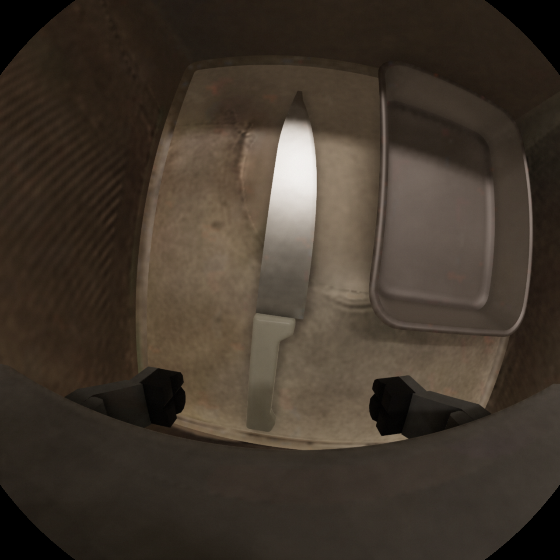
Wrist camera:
(1) I'd like the distance from the camera to the knife near (276, 276).
Solution: 20.4 centimeters
(2) Give me the depth of the spot at pixel (45, 145).
Solution: 8.1 centimeters
(3) Guess how far the gray tray near (456, 274) is from the lens.
Solution: 19.9 centimeters
(4) How far back from the lens is the spot at pixel (448, 364)?
Solution: 20.8 centimeters
(5) farther from camera: the spot at pixel (92, 333) or the spot at pixel (295, 406)?
Solution: the spot at pixel (295, 406)
(6) If I'm looking through this camera, how far away is the spot at pixel (293, 87)?
Solution: 19.9 centimeters
(7) Give the 3D distance separating the knife near (276, 276) and the gray tray near (456, 274).
Solution: 18.5 centimeters
(8) Out of the spot at pixel (405, 244) and the spot at pixel (50, 310), which one is the farther away?
Solution: the spot at pixel (405, 244)
